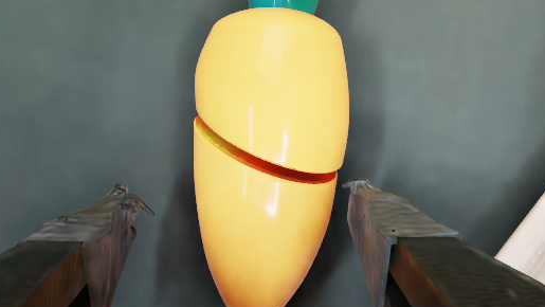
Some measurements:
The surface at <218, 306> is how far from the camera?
0.149 m
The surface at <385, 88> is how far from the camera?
0.150 m
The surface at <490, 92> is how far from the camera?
0.150 m
